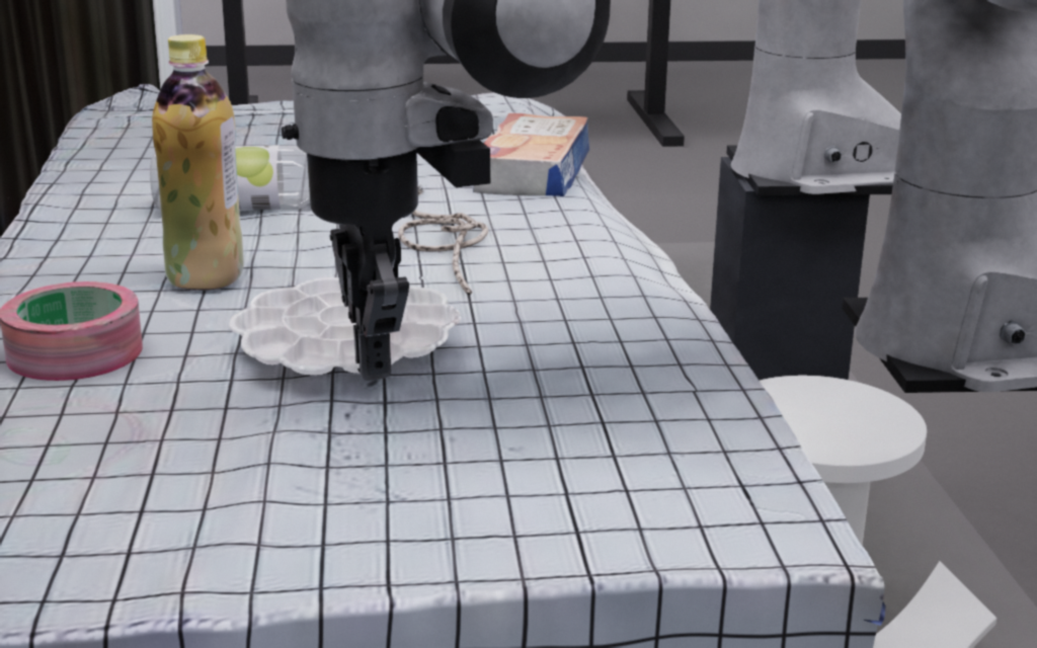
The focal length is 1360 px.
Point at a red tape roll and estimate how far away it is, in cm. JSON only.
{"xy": [50, 315], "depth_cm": 109.1}
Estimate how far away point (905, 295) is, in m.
1.054
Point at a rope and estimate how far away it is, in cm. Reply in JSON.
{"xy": [471, 222], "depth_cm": 133.1}
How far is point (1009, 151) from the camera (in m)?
0.991
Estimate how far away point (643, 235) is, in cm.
143.5
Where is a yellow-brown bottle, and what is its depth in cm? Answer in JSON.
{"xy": [216, 261], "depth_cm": 118.4}
